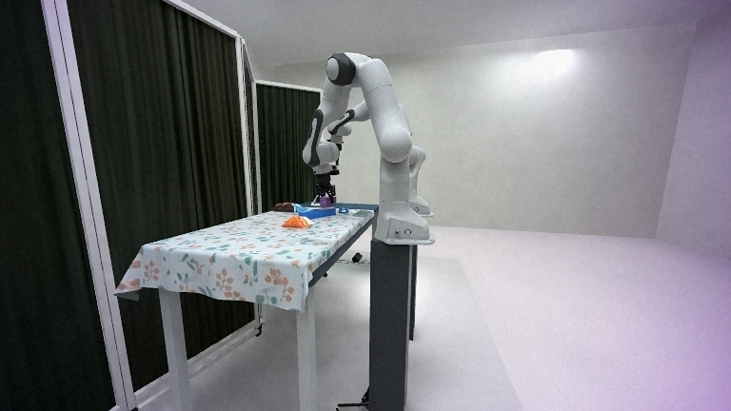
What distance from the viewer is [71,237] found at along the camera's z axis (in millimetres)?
755

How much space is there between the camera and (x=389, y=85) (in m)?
0.786

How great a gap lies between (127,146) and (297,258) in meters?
0.792

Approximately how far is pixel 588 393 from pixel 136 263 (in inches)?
75.08

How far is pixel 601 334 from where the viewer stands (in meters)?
1.468

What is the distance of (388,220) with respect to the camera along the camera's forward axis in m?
0.818

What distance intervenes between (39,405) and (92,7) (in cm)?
124.5

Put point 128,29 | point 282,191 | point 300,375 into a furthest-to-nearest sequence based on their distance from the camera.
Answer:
point 282,191
point 128,29
point 300,375

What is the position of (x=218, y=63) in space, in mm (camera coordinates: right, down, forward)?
(-696, -673, 1116)

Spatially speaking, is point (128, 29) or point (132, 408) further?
point (132, 408)

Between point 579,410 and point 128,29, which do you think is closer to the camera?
point 128,29

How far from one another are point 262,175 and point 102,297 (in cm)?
120.6

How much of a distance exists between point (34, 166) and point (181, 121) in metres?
0.441

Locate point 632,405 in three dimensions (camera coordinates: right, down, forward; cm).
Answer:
(115.5, 86.6, 102.0)

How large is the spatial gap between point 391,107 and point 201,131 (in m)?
0.884

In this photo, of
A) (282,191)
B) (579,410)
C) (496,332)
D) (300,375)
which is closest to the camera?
(300,375)

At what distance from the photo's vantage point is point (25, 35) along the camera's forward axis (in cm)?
64.7

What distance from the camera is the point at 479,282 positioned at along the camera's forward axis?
215.1 cm

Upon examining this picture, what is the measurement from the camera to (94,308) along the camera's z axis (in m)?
0.819

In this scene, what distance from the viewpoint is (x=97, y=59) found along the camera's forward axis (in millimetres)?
783

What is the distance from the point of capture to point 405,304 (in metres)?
0.848

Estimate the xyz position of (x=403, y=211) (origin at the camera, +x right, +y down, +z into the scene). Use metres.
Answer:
(0.132, 0.022, 0.826)
